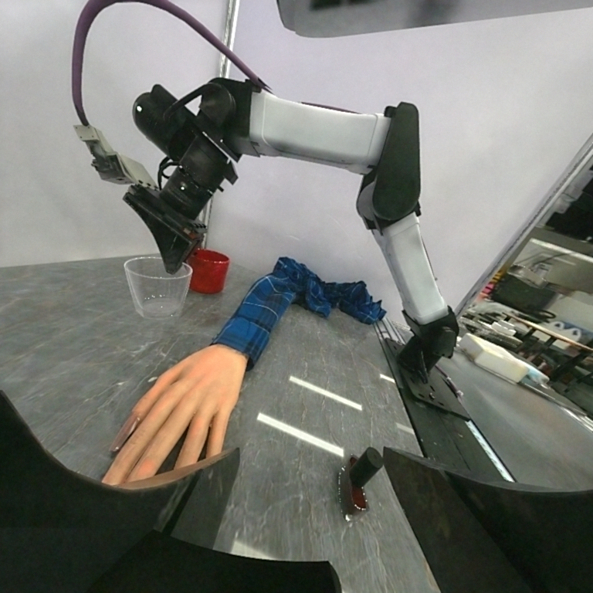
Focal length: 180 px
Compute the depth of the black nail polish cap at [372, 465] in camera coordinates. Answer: I'd estimate 14.6 centimeters.
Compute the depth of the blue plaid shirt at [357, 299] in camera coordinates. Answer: I'd estimate 58.1 centimeters.
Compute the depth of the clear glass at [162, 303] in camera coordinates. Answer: I'd estimate 27.9 centimeters.
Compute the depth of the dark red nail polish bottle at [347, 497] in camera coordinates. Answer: I'd estimate 15.7 centimeters.
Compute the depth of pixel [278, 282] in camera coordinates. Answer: I'd estimate 44.4 centimeters.
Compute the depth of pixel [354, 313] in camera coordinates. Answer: I'd estimate 57.4 centimeters.
